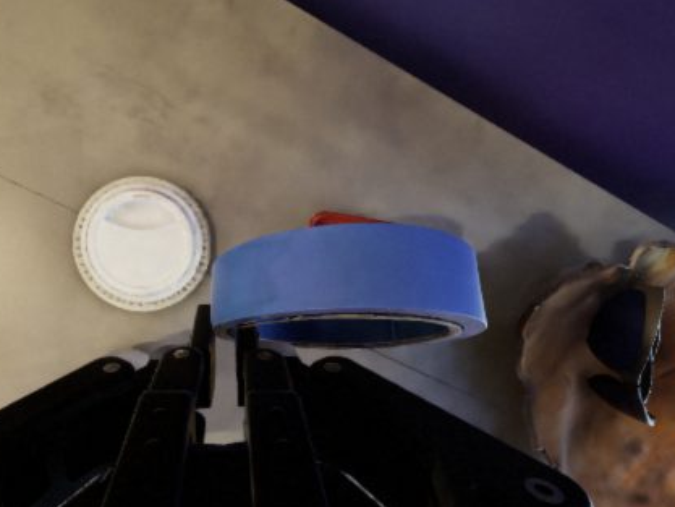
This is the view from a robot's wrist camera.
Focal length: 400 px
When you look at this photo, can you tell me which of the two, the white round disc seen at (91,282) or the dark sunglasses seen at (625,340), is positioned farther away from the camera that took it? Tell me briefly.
The more distant is the dark sunglasses.
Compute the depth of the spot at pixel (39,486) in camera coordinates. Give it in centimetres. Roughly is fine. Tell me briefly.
Around 8 cm.
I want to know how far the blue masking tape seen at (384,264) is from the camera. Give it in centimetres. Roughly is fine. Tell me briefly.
I'd say 11 cm.
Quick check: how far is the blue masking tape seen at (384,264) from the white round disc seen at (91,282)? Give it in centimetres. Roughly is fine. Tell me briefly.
I get 25 cm.
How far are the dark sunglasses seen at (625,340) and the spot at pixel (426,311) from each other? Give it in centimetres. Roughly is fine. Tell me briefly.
Around 33 cm.
